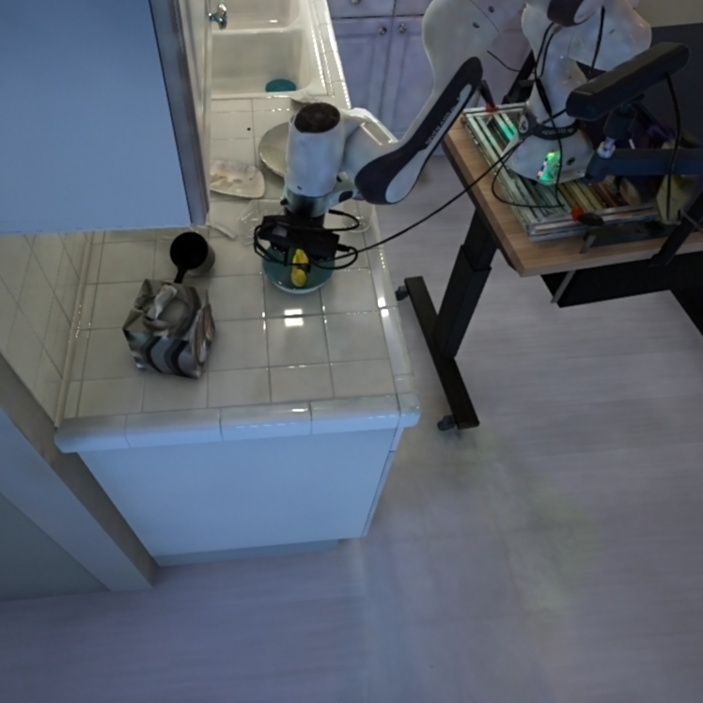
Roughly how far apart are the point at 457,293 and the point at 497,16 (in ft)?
3.503

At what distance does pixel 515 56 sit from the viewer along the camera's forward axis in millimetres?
2434

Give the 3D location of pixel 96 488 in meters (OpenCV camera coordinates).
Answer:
(-0.523, 0.278, 1.200)

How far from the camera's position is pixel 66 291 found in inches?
41.47

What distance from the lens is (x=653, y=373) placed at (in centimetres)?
226.3

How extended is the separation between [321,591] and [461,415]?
27.49 inches

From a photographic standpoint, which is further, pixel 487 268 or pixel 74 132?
pixel 487 268

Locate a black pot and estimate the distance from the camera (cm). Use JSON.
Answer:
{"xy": [190, 247], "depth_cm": 118.4}

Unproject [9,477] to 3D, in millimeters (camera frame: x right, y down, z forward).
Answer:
(-574, 211, 973)

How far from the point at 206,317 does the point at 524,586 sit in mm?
1318

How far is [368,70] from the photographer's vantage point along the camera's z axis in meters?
2.388

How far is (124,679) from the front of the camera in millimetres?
1593

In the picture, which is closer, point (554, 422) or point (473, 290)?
point (473, 290)

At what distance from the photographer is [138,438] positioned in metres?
0.998

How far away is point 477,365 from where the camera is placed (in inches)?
87.32

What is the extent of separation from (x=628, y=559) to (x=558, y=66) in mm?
1436

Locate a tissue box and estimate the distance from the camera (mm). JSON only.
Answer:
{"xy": [150, 343], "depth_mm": 971}

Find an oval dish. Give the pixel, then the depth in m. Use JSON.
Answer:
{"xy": [235, 184], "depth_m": 1.331}

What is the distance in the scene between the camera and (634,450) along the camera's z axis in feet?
6.847

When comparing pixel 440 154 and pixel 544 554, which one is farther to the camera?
pixel 440 154
